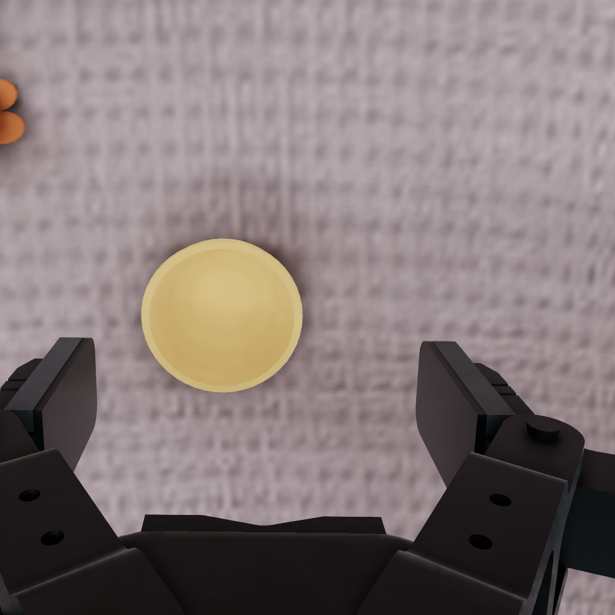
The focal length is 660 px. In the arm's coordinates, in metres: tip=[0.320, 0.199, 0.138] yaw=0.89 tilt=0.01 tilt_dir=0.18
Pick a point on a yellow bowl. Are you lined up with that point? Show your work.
Yellow bowl: at (235, 336)
Going straight down, the gripper lands at: (253, 288)
Offset right in the picture ≈ -0.006 m
Offset up in the picture ≈ -0.016 m
Picture right, in the arm's axes = (cos(yaw), sin(yaw)) = (cos(0.89), sin(0.89)) = (0.629, 0.777)
Picture up, in the arm's axes = (-sin(yaw), cos(yaw)) = (-0.777, 0.629)
Move = offset right * picture right + offset up * picture up = -0.006 * (0.629, 0.777) + (-0.016) * (-0.777, 0.629) = (0.009, -0.015) m
New position = tip + move = (0.320, 0.199) + (0.009, -0.015) = (0.329, 0.184) m
Length of the move = sqrt(0.009^2 + (-0.015)^2) = 0.017 m
Lined up (within 0.02 m)? 0.017 < 0.02, so yes
